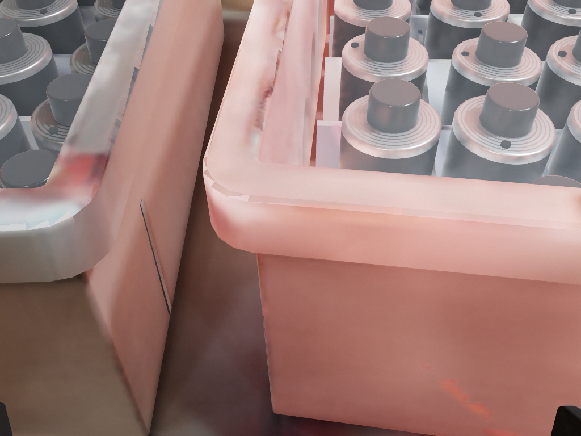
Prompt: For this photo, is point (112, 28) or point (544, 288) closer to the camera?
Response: Point (544, 288)

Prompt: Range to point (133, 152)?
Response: 15.2 centimeters

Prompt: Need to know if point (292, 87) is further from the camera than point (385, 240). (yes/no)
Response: Yes

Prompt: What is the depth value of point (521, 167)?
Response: 19.1 centimeters

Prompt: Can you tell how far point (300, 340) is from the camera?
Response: 17.6 centimeters

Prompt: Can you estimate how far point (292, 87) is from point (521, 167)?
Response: 7.9 centimeters

